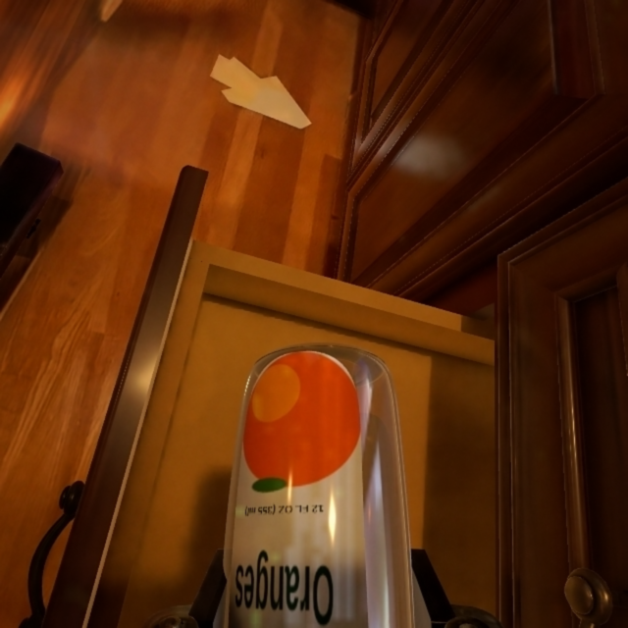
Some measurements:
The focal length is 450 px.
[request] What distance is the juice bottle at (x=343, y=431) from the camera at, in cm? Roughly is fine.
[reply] around 13cm
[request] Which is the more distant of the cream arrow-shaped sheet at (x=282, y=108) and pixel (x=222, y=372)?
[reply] the cream arrow-shaped sheet at (x=282, y=108)
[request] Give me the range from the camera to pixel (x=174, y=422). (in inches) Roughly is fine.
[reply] around 14in
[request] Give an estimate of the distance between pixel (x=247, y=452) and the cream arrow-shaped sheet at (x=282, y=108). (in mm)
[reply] around 1019mm
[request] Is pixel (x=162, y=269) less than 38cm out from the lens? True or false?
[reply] true
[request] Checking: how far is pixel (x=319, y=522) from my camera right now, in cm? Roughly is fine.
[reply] around 12cm
